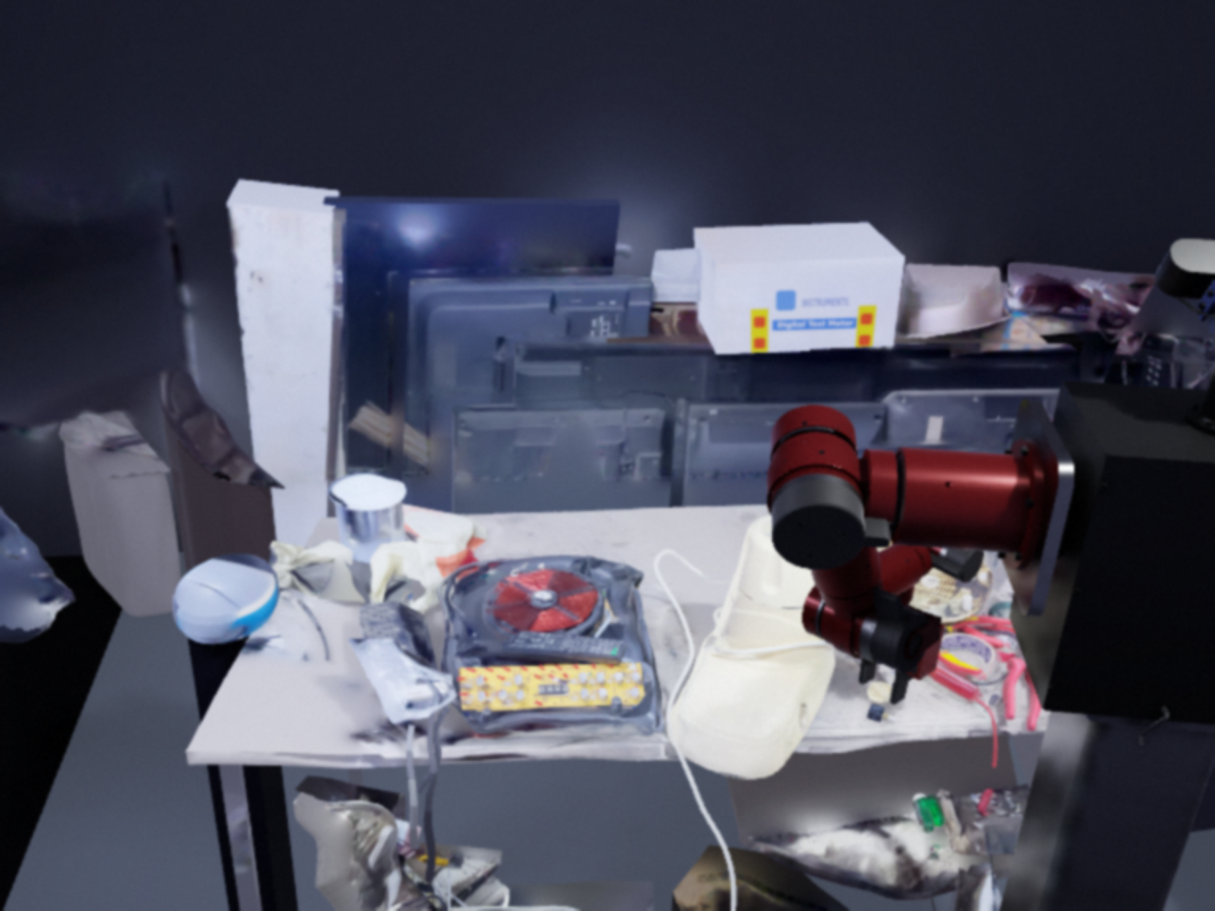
Q: Check which of the dark brown box @ <239, 491> and the yellow circuit board @ <605, 679> is farther from the camera.
A: dark brown box
Q: is the white test meter box @ <785, 279> thinner than 4 ft across
Write 1 for yes and 0 for no.
A: 1
Q: What is the depth value of the white test meter box @ <785, 279>? Measure in feet. Leave out the unit.
A: 10.5
